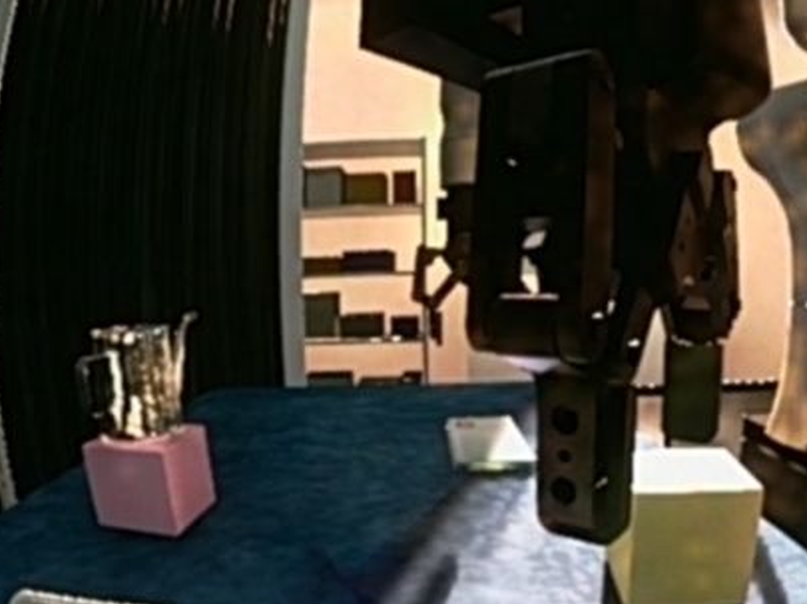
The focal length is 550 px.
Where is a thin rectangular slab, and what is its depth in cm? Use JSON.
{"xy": [479, 435], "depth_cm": 57.9}
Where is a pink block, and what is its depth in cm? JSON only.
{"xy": [168, 471], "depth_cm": 33.7}
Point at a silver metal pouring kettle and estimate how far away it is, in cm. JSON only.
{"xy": [142, 399], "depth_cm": 34.0}
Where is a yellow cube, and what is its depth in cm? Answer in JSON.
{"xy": [710, 553], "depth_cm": 25.9}
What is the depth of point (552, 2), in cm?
12.2
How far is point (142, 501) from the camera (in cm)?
33.7
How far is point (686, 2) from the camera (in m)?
0.106
